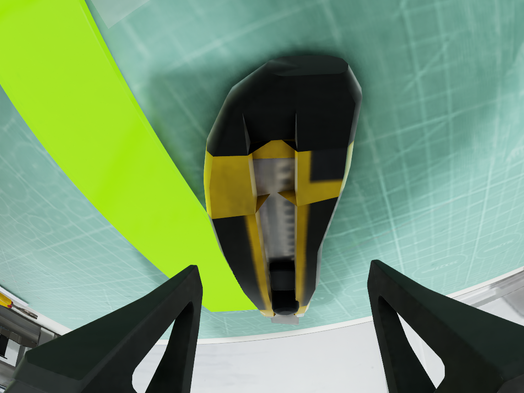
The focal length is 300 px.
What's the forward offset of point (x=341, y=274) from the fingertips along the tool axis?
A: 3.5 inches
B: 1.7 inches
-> B
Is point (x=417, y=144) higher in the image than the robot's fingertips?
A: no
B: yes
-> B
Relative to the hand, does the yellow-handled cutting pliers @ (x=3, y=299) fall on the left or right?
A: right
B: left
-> B
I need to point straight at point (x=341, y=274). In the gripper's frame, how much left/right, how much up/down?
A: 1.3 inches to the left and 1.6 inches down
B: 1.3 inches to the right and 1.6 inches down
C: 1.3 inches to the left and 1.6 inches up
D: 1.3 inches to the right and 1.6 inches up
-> B
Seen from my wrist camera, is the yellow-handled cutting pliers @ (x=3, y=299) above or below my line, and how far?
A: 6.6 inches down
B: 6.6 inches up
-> A
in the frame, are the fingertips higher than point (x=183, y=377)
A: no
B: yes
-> B
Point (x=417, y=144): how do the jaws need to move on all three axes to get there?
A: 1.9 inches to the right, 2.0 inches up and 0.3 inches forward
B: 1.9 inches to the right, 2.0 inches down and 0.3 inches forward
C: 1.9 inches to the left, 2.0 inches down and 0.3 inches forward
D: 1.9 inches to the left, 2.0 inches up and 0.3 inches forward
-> A
